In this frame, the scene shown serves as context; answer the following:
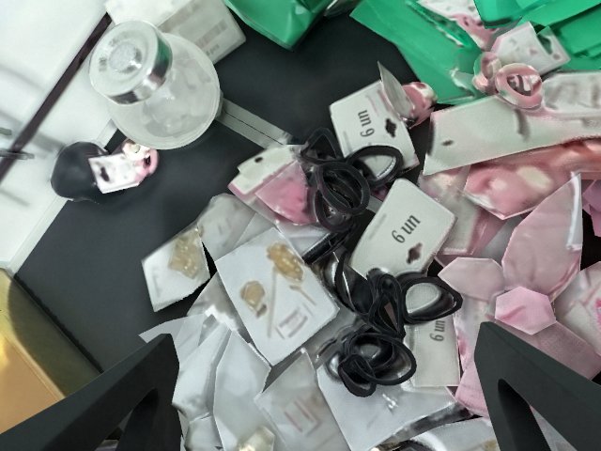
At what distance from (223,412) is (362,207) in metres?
0.152

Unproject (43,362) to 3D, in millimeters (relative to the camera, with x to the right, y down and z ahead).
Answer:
(-189, 101, 283)

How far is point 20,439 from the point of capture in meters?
0.066

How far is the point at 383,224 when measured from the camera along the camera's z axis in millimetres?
236

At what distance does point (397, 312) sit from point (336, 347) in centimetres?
4.4

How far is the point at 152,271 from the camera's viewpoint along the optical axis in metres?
0.317

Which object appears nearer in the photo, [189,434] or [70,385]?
[189,434]

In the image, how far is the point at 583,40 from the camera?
25.5 centimetres

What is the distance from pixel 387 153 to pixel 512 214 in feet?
0.291

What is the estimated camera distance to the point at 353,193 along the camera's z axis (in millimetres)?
257

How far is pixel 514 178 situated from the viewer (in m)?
0.222

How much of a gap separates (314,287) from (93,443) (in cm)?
17.9

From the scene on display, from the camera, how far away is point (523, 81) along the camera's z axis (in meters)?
0.253

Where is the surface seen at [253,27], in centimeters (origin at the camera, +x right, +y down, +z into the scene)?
(-4.2, -17.5, 34.1)

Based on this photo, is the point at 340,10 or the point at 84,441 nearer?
the point at 84,441

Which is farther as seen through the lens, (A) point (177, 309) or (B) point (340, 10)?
(B) point (340, 10)

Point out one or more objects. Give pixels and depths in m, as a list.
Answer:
- large gold box (69,369): 0.292 m
- clear round jar (199,89): 0.291 m
- hair tie card (408,240): 0.233 m
- flat plastic packet (293,389): 0.231 m
- white jewelry packet (282,320): 0.244 m

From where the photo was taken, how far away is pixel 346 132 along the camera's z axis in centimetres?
27.3
